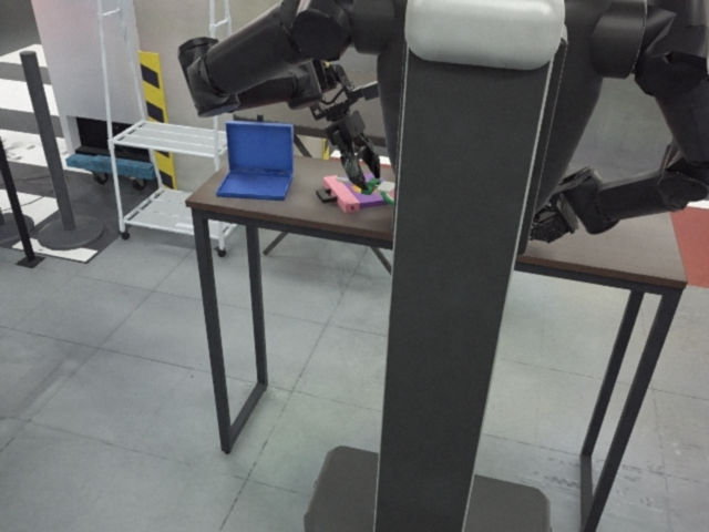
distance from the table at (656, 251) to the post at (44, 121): 2.52 m
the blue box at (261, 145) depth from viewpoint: 1.66 m
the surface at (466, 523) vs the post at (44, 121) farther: The post at (44, 121)
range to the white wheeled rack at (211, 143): 2.97 m
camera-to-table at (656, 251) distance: 1.42 m
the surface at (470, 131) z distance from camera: 0.71 m
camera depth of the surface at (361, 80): 2.97 m
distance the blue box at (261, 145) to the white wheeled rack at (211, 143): 1.40 m
